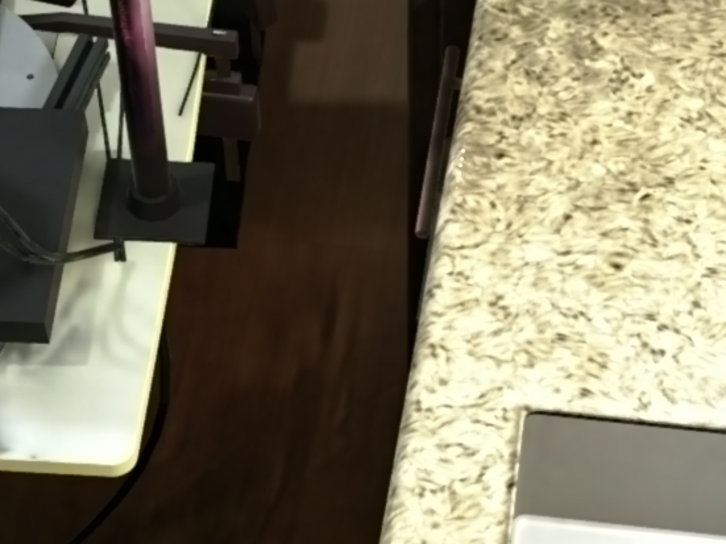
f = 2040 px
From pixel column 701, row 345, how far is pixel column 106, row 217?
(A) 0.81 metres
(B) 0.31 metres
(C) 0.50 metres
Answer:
(C) 0.50 metres
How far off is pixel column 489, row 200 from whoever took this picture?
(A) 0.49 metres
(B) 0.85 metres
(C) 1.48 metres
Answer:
(C) 1.48 metres
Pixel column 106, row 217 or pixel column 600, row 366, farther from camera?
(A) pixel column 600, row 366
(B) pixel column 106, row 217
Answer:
(B) pixel column 106, row 217
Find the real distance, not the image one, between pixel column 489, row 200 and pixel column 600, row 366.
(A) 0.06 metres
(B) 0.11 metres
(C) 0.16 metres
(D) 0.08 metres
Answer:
(C) 0.16 metres
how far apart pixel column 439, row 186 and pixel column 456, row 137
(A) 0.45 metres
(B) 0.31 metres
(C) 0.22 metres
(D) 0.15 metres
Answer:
(C) 0.22 metres
